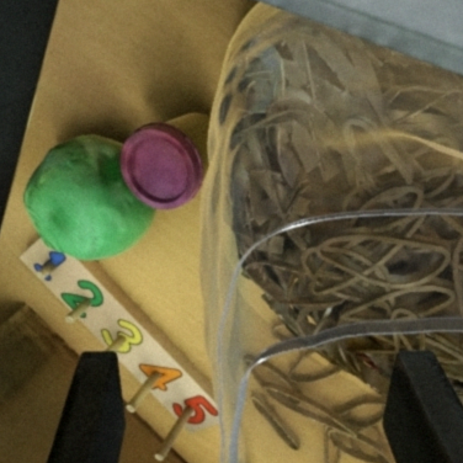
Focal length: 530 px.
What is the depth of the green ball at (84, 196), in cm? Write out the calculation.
Real size ≈ 7.8 cm
Endpoints: (56, 144), (116, 256)
Size in pixels = √((116 − 56)² + (256 − 144)²) = 127 px
Depth = focal length × real size / size in pixels = 530 × 7.8 / 127 = 32.6 cm
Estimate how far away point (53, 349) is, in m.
0.48
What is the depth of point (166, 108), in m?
0.34
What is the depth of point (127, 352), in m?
0.44
